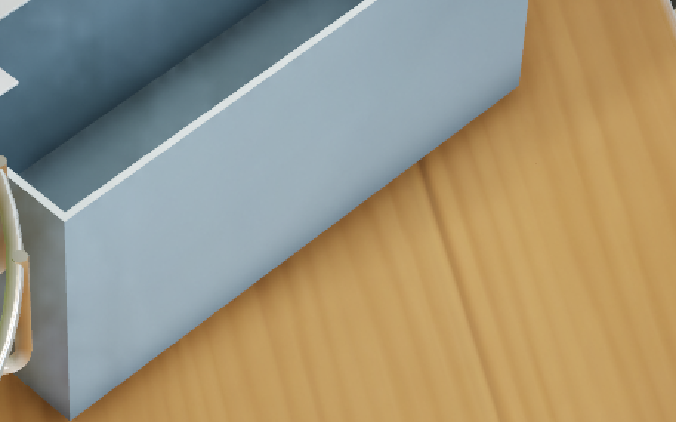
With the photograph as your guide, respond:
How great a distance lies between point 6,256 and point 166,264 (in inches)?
7.04

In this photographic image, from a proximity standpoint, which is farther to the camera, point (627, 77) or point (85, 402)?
point (627, 77)

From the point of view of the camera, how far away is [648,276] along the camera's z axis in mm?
945

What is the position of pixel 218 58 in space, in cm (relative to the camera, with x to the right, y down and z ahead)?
(-3.3, -4.2, 98.6)

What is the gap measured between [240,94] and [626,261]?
12.8 centimetres

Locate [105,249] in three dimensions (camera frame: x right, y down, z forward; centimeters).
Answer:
(-5.6, 0.9, 87.0)

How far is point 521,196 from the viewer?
962mm

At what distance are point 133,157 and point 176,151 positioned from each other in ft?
0.303

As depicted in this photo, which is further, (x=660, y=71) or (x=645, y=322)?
(x=660, y=71)

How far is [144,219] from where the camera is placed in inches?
34.47

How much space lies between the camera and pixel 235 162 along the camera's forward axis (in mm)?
894

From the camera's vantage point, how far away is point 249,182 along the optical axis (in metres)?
0.904

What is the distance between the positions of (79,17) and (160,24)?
0.122 ft

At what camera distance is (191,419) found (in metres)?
0.907

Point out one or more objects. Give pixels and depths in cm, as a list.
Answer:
- wire spice rack (5, 230): 72.3 cm

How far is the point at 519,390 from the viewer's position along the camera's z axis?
0.917 meters

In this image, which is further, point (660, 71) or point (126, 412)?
point (660, 71)

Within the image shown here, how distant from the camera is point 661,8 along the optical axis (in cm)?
101.1
